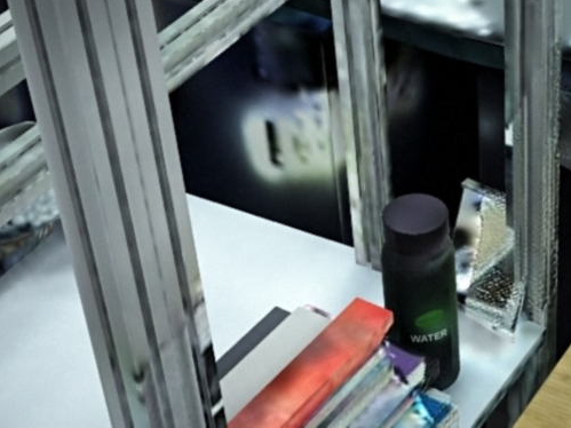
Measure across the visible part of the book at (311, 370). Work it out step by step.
True size ≈ 5.0 cm
Edge pixels: (296, 355), (332, 392)
Size in pixels = √((332 - 296)² + (392 - 355)²) = 52 px
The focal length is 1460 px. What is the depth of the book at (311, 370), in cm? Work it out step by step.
Distance from the camera = focal length × true size / size in pixels = 1460 × 5.0 / 52 = 140.4 cm
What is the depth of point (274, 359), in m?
1.45
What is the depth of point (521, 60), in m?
1.49
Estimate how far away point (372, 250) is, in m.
1.77
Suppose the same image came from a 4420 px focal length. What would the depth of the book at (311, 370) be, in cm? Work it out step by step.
Distance from the camera = focal length × true size / size in pixels = 4420 × 5.0 / 52 = 425.0 cm
